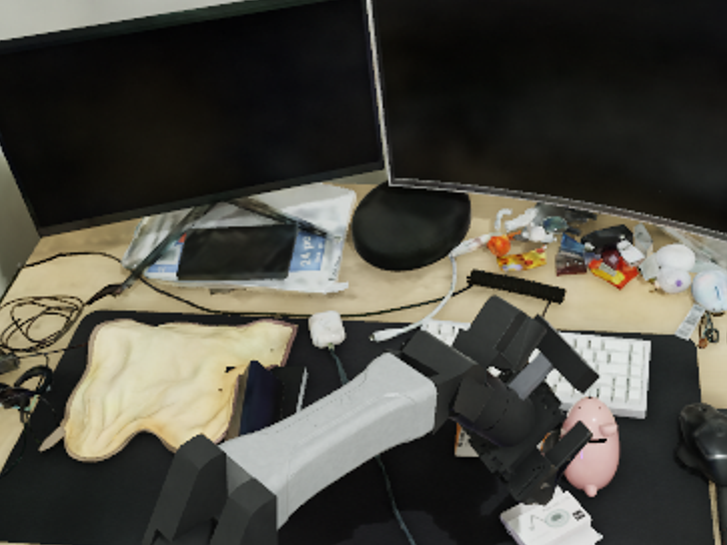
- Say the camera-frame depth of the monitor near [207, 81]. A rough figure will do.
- 5 feet
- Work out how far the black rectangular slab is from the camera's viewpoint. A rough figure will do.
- 5 feet
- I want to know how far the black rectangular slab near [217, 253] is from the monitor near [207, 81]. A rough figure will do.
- 1 foot
